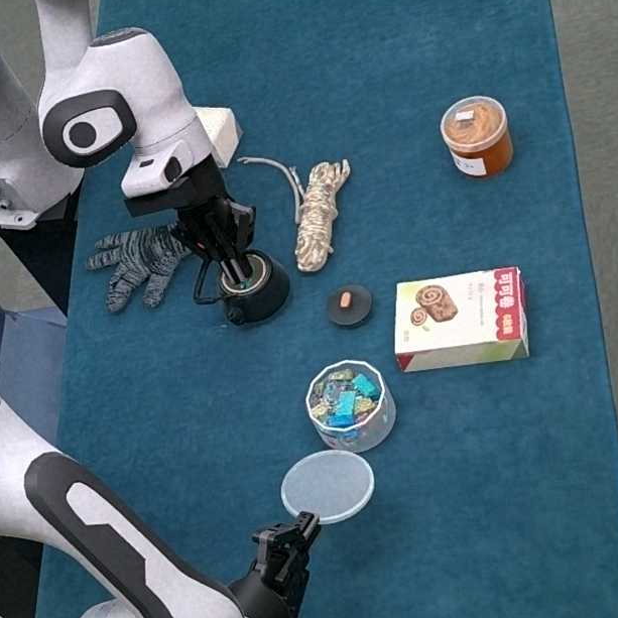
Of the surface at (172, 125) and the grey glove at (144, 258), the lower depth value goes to the surface at (172, 125).
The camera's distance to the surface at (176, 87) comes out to 1.68 m.
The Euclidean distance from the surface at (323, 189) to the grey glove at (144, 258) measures 0.27 m.
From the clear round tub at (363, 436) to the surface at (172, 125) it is 0.43 m.
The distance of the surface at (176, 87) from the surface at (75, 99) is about 0.12 m.
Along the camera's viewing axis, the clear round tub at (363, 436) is 1.64 m out.
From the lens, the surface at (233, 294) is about 1.78 m away.
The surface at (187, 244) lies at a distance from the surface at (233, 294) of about 0.09 m.
